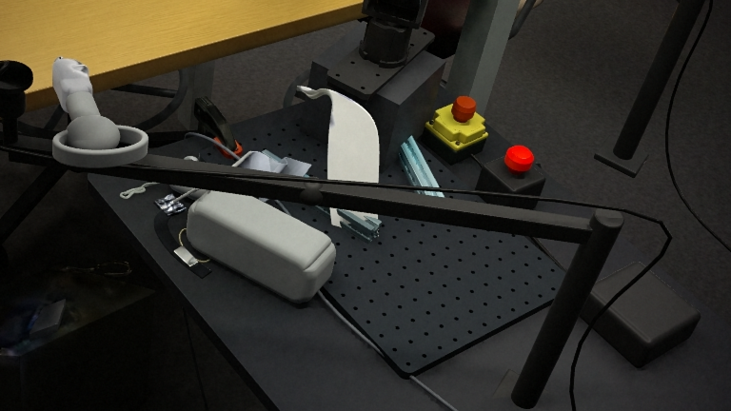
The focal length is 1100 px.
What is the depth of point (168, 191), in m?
1.46
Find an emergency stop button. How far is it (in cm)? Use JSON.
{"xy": [443, 135], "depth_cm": 160.6}
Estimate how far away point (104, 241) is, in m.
2.57
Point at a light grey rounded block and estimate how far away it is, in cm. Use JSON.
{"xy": [260, 230], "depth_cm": 132.0}
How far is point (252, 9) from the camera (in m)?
1.57
